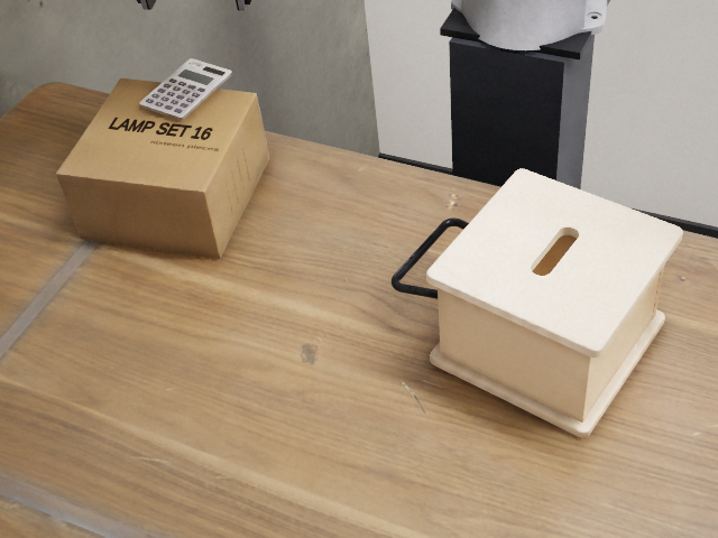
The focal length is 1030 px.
How much distance separates the camera from the calculator near (204, 79)?
Answer:
The camera is 104.3 cm from the calculator near (204, 79).
If you stretched a string from the cardboard box near (146, 166) straight to the calculator near (204, 79), how long would it be?
Answer:
I get 13.1 cm.
Along the camera's depth axis, how much farther is the black handle near (415, 288) than the wooden box near (601, 323)?
Answer:
The black handle near (415, 288) is farther by 11.8 cm.
Need depth of the cardboard box near (146, 166) from the camera.
Answer:
Roughly 96.5 cm.
please estimate depth for the point at (33, 200)
Answer:
Maybe 108.3 cm.
Report the depth value at the point at (163, 77).
Answer:
Close to 146.6 cm.
Which is nearer in depth, the point at (396, 197) or the point at (516, 257)?
Answer:
The closer one is the point at (516, 257).
Judging by depth only, is the point at (706, 488) nearer to the viewer than the point at (377, 222)? Reply YES or NO.
Answer:
YES
